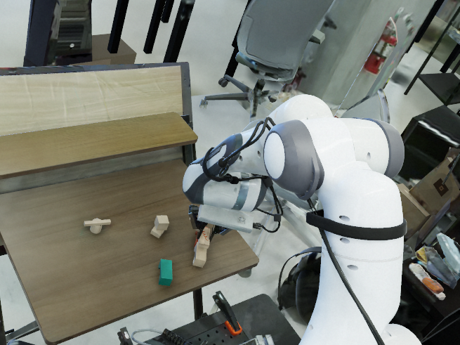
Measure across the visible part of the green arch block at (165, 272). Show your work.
True size ≈ 6.6 cm
Edge pixels: (165, 259), (165, 285)
Apparent size = 285 − 259 = 26 px
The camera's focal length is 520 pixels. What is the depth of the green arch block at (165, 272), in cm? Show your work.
Depth = focal length × true size / apparent size = 520 × 6.6 / 26 = 132.0 cm
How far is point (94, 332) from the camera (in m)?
1.92
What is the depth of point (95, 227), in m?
1.36
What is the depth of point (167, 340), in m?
1.17
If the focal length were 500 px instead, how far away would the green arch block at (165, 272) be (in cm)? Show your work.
Depth = focal length × true size / apparent size = 500 × 6.6 / 26 = 126.9 cm
